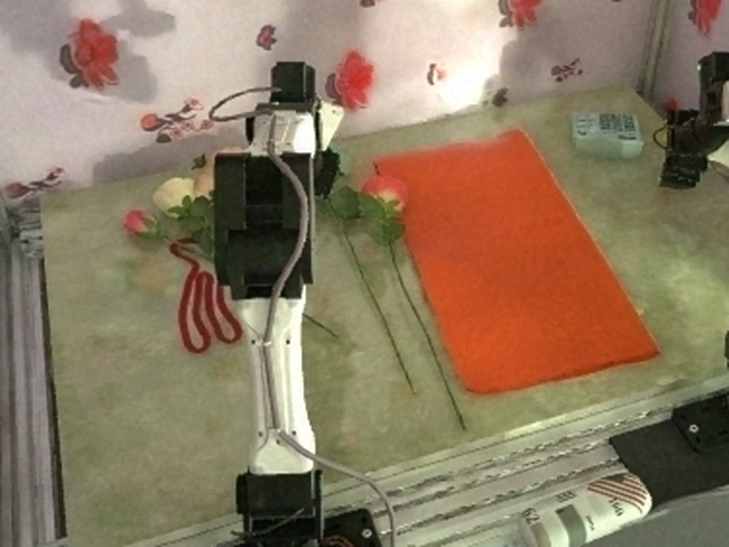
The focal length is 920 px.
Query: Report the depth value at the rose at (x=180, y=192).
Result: 1.48 metres
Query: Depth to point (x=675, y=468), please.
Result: 1.11 metres
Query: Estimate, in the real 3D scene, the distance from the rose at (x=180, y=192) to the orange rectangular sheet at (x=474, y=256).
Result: 0.48 metres
